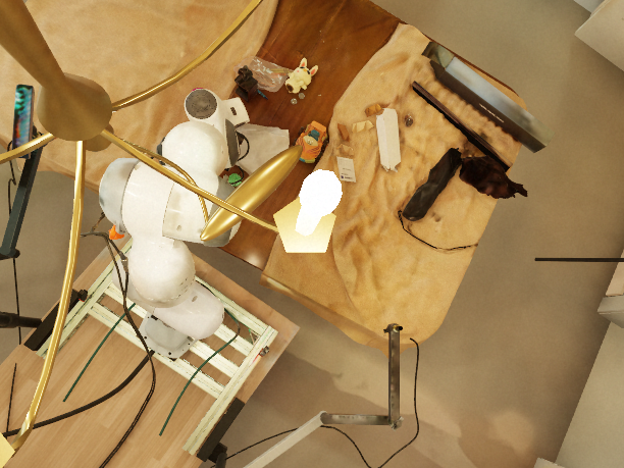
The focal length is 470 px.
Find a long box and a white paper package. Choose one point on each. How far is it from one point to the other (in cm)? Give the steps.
Long box: pixel (455, 68), depth ≈ 155.2 cm
White paper package: pixel (392, 142), depth ≈ 148.8 cm
Difference in the image plane ≈ 33.9 cm
Depth difference = 155.2 - 148.8 = 6.4 cm
Straight-line distance = √(difference in the image plane² + depth difference²) = √(33.9² + 6.4²) = 34.5 cm
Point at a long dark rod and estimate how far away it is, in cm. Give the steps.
Pixel: (491, 150)
Edges: (412, 85), (509, 168)
Span in pixels = √((509 - 412)² + (168 - 85)²) = 128 px
True span ≈ 43.7 cm
Depth = focal length × true span / span in pixels = 470 × 43.7 / 128 = 160.5 cm
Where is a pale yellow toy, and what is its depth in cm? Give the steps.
Pixel: (297, 79)
Edges: (289, 92), (306, 67)
Span in pixels = √((306 - 289)² + (92 - 67)²) = 30 px
True span ≈ 9.9 cm
Depth = focal length × true span / span in pixels = 470 × 9.9 / 30 = 155.1 cm
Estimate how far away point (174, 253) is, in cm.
76.1
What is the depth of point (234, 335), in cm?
137.8
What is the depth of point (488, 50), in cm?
257.3
